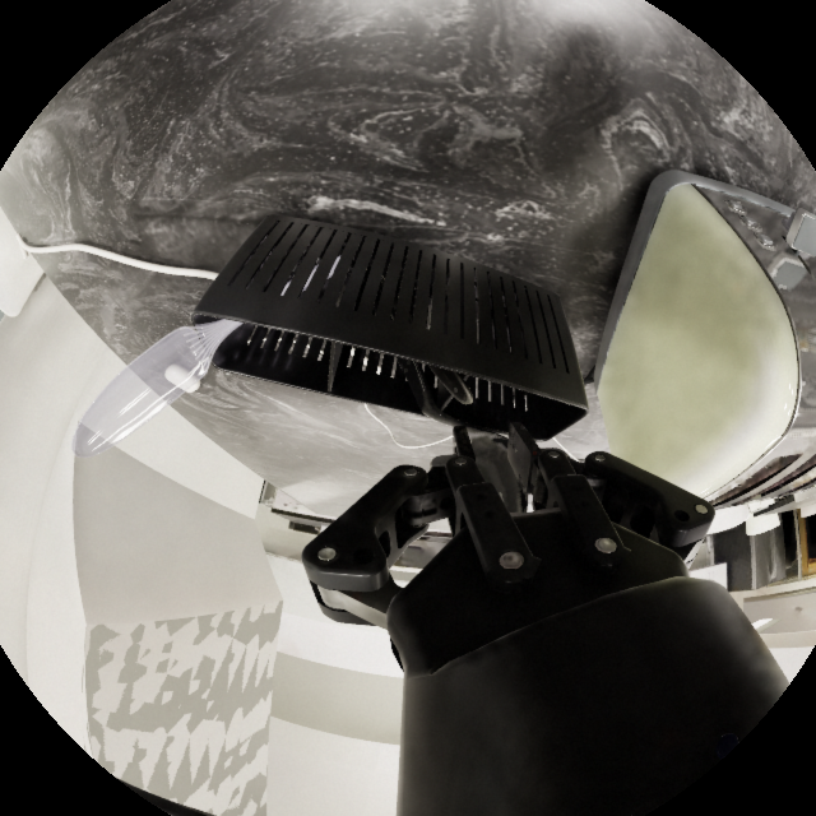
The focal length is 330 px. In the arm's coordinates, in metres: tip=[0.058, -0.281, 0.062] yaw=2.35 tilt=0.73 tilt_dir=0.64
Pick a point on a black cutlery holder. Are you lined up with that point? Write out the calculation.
Black cutlery holder: at (451, 325)
Where the gripper would land if lowered vertically: (482, 275)
Gap right in the image ~ -0.023 m
Gap up in the image ~ 0.018 m (as if seen from straight overhead; perspective puts the point's pixel below the landing spot)
Image right, in the arm's axes = (cos(yaw), sin(yaw)) = (cos(2.35), sin(2.35)) = (-0.703, 0.711)
Image up, in the arm's axes = (-sin(yaw), cos(yaw)) = (-0.711, -0.703)
Move = gap right * image right + gap up * image up = -0.023 * (-0.703, 0.711) + 0.018 * (-0.711, -0.703) = (0.003, -0.029) m
Goal = tip + move = (0.058, -0.281) + (0.003, -0.029) = (0.061, -0.310) m
Length of the move = sqrt(0.003**2 + (-0.029)**2) = 0.029 m
Lined up (within 0.02 m)? 0.029 >= 0.02, so no
